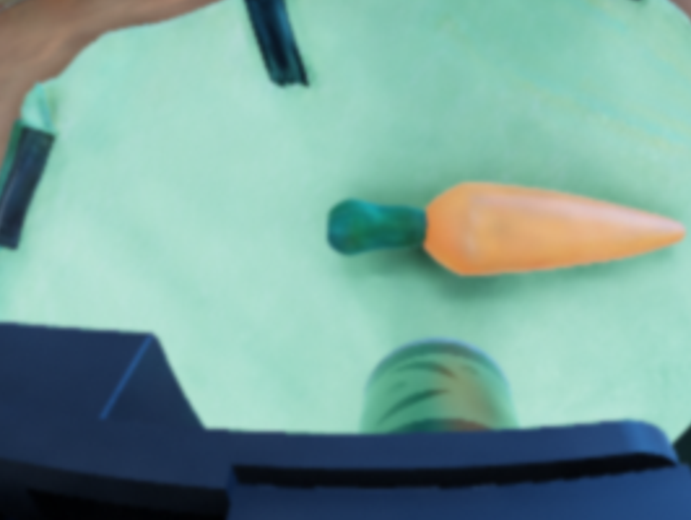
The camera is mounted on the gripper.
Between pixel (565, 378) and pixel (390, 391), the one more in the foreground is pixel (390, 391).
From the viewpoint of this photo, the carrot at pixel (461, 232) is 18.4 cm away.
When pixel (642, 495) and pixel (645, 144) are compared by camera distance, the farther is pixel (645, 144).
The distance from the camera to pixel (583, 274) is 21.2 cm.
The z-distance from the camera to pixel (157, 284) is 22.5 cm.
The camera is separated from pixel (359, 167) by 21.2 cm.
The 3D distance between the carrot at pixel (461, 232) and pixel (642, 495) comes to 15.2 cm.
